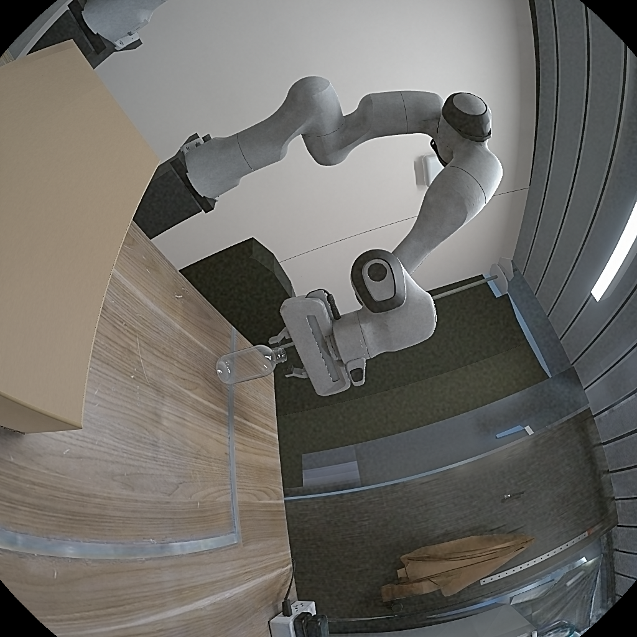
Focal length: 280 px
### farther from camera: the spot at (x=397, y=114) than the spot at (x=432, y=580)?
No

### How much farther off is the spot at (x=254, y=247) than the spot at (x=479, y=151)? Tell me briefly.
105.6 centimetres, approximately.

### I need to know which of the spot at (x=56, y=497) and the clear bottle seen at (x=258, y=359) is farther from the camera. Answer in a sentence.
That would be the clear bottle seen at (x=258, y=359).

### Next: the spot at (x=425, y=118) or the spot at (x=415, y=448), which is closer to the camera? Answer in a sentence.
The nearer one is the spot at (x=425, y=118).

